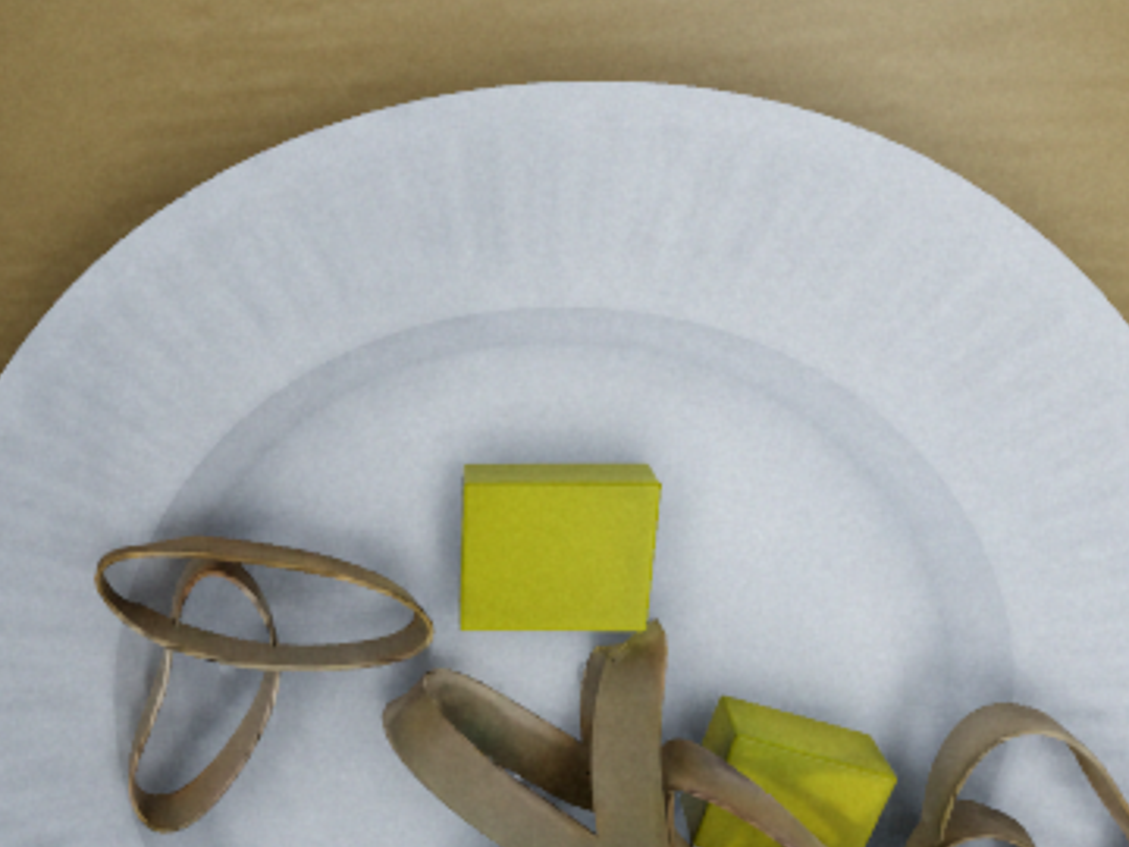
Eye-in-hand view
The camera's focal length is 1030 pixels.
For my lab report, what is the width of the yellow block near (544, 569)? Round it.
It measures about 3 cm.
